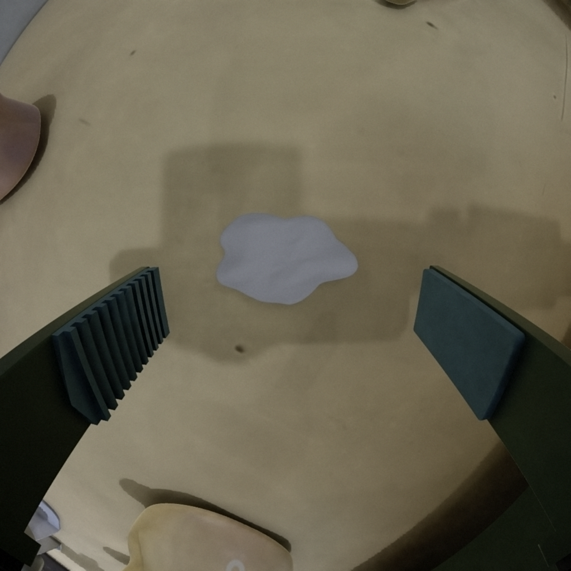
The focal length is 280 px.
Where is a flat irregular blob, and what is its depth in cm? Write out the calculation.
Position in the image: (251, 245)
Endpoints: (224, 255), (357, 263)
Apparent span = sqrt((357 - 224)^2 + (263 - 255)^2) = 133 px
True span ≈ 6.3 cm
Distance = focal length * true span / apparent span = 280 * 6.3 / 133 = 13.3 cm
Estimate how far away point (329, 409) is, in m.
0.153
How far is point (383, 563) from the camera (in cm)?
18.5
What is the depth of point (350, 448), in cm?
15.8
